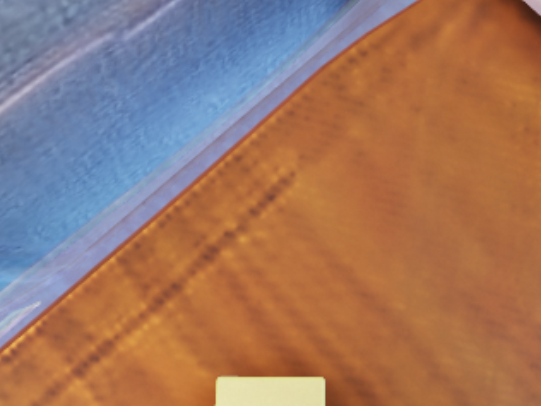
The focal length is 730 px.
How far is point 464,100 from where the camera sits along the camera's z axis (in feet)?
0.818

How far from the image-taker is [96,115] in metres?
0.427

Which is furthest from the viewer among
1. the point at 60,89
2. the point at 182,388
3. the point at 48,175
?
the point at 48,175

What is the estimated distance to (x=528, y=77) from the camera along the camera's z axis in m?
0.250

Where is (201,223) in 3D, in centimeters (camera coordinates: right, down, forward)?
(-2.3, 0.7, 24.4)

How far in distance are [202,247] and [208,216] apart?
0.034 ft

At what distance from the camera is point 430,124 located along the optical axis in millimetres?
248

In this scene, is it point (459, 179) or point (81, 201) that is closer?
point (459, 179)

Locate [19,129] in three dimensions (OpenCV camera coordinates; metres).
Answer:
(-0.130, -0.038, 0.394)

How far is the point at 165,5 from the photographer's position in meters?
0.401

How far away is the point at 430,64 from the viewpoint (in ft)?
0.833

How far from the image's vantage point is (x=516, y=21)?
25.6 centimetres

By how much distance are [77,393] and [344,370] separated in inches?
3.24

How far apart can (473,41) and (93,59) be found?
216mm

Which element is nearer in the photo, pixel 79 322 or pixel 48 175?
pixel 79 322

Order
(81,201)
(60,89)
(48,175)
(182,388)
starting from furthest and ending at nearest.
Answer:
1. (81,201)
2. (48,175)
3. (60,89)
4. (182,388)

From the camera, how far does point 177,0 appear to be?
1.324 ft

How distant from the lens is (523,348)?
0.739 ft

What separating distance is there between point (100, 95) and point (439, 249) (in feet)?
0.808

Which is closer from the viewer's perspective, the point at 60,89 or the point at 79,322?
the point at 79,322

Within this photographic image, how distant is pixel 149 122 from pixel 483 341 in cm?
29.1

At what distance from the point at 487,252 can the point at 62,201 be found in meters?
0.298

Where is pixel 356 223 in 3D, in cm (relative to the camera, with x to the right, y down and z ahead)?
(2.8, 0.7, 24.0)
